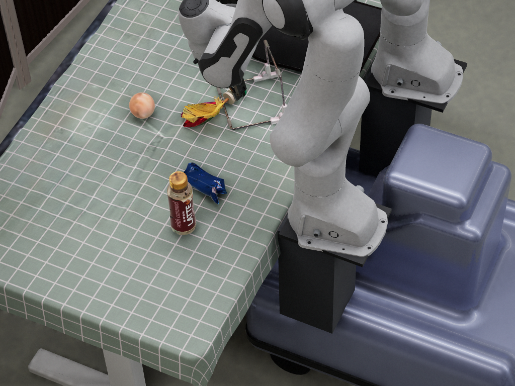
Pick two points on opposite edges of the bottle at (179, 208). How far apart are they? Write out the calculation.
Actual size: about 5.3 cm
Edge pixels: (169, 210), (193, 207)
Size in pixels = sqrt((193 - 169)^2 + (210 - 207)^2) = 24 px
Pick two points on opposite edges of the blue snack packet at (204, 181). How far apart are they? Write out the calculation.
Actual size: about 4.8 cm
Edge pixels: (198, 190), (210, 174)
Size in pixels = sqrt((210 - 198)^2 + (190 - 174)^2) = 20 px
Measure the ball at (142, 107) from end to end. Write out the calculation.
Actual size: about 6.2 cm
Edge pixels: (142, 92), (142, 118)
Size in pixels = 118 - 92 = 26 px
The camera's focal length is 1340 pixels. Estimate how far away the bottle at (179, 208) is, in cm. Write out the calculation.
Depth = focal length * actual size / size in pixels = 1340 * 5.3 / 24 = 295.9 cm
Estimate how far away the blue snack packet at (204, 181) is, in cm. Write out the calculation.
Depth = focal length * actual size / size in pixels = 1340 * 4.8 / 20 = 321.6 cm
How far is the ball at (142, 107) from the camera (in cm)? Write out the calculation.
Depth = focal length * actual size / size in pixels = 1340 * 6.2 / 26 = 319.5 cm
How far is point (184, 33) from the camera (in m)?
2.905
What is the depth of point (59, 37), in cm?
444.7
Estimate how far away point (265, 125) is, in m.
3.203
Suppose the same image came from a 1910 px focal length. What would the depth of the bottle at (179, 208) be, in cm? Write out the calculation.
Depth = focal length * actual size / size in pixels = 1910 * 5.3 / 24 = 421.8 cm
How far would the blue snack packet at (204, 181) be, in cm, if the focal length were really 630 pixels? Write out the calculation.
Depth = focal length * actual size / size in pixels = 630 * 4.8 / 20 = 151.2 cm
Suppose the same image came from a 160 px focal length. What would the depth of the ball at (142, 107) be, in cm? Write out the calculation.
Depth = focal length * actual size / size in pixels = 160 * 6.2 / 26 = 38.2 cm
